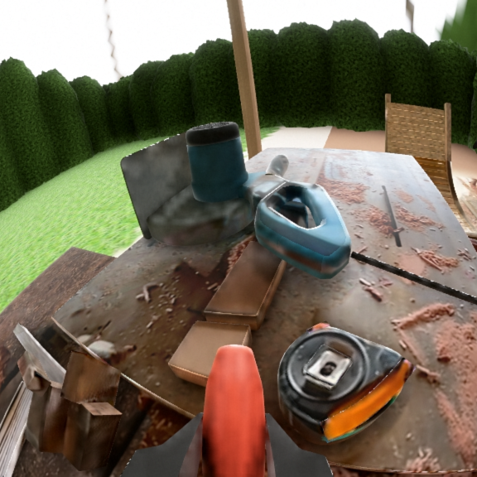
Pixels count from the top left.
To line up on the blue circular saw at (163,190), the camera view shows the gripper should go up.
The move that takes the tool tip to the wooden marking gauge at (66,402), in its own frame, is 13.7 cm to the left, 6.0 cm down and 6.3 cm forward.
The straight-line distance between the gripper tips and the black tape measure is 9.8 cm.
The off-center distance of the blue circular saw at (163,190) from the gripper centerline is 13.1 cm to the left.
Only counting the approach direction, the blue circular saw at (163,190) is forward of the fingertip plane by 30.6 cm.
